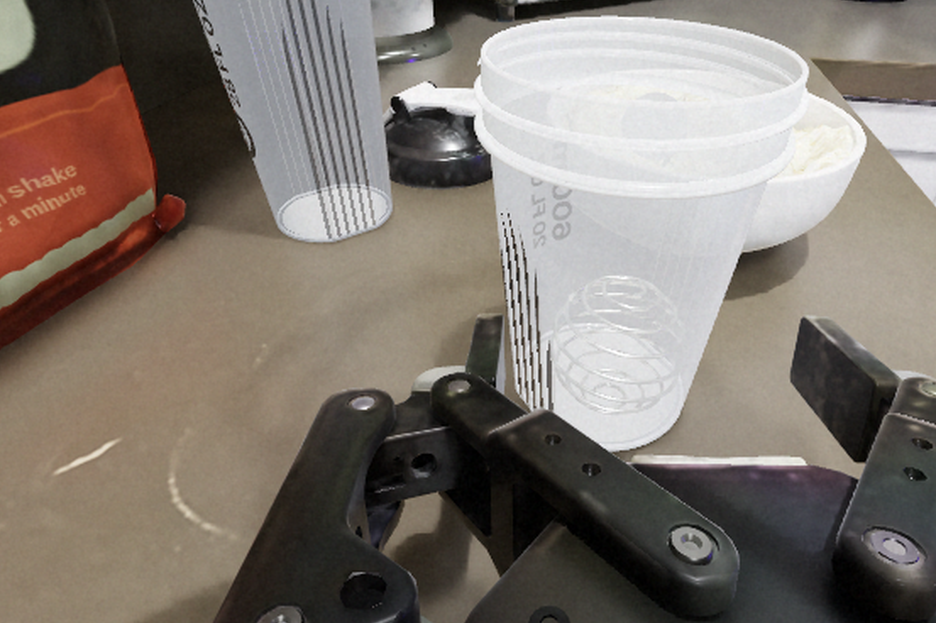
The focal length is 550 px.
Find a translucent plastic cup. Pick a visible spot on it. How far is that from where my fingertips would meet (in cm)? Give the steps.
Where the fingertips would meet: at (641, 328), depth ~ 17.0 cm
Translucent plastic cup: at (627, 122), depth ~ 12.0 cm
Forward = object depth - fingertip depth = 12.0 - 17.0 = -5.0 cm
Right of the fingertips ~ -1.3 cm
Down from the fingertips ~ -4.8 cm
Total distance = sqrt(forward**2 + right**2 + down**2) = sqrt((-5.0)**2 + (-1.3)**2 + (-4.8)**2) = 7.1 cm
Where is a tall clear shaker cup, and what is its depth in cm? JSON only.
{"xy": [320, 121], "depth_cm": 27.5}
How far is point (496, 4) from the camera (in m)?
0.766
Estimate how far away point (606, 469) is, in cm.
8.2
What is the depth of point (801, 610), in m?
0.068
